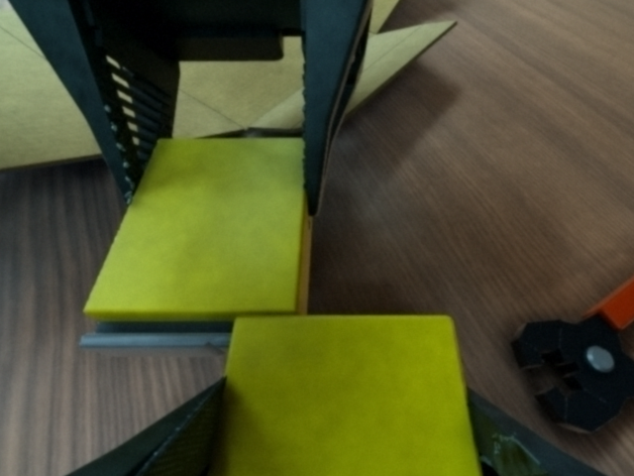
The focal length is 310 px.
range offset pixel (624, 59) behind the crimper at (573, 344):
4.1 inches.
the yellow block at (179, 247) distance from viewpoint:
4.0 inches.
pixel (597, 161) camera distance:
6.7 inches.
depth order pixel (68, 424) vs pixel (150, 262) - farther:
Pixel (68, 424).
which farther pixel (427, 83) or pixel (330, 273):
Pixel (427, 83).
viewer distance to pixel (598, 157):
6.8 inches.
